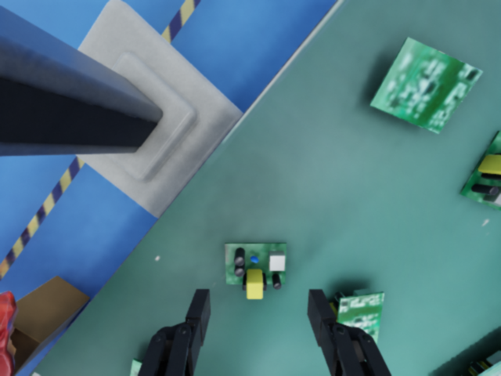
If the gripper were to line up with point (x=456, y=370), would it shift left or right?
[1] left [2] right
[2]
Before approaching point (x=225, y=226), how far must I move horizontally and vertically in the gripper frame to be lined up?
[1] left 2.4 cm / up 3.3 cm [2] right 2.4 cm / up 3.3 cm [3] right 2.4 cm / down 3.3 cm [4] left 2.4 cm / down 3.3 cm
[1]
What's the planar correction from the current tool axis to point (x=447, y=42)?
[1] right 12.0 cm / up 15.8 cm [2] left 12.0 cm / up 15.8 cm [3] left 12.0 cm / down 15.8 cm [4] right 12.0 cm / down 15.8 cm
[1]
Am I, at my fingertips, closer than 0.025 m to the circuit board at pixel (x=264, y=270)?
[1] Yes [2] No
[2]
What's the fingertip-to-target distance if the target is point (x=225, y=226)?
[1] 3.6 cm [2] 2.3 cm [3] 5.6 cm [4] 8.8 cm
[3]
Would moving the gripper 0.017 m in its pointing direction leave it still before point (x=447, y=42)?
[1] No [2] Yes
[2]
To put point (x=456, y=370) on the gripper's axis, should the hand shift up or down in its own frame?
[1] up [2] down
[2]
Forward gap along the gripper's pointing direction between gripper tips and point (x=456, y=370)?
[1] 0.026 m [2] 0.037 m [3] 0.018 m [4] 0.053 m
[2]
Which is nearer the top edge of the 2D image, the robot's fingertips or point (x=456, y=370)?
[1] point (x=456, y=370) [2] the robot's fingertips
[2]
